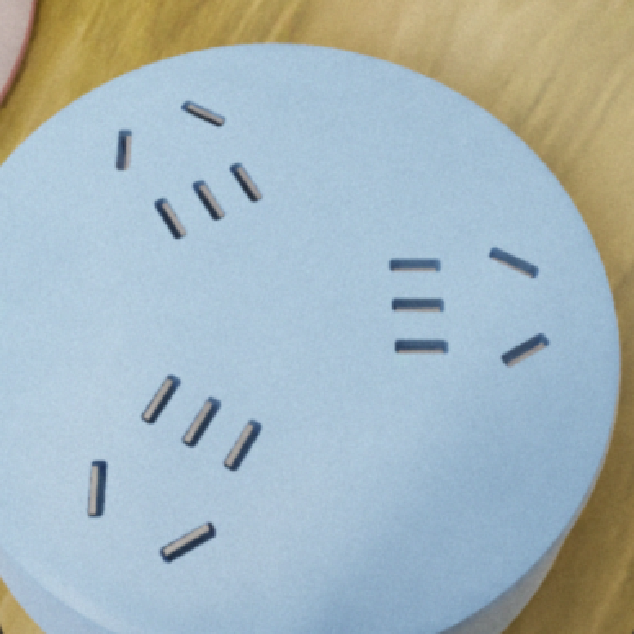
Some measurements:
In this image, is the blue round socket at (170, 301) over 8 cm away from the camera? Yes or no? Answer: Yes
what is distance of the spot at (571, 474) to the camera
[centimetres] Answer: 12.6 cm
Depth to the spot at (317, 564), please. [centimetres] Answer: 11.9 cm
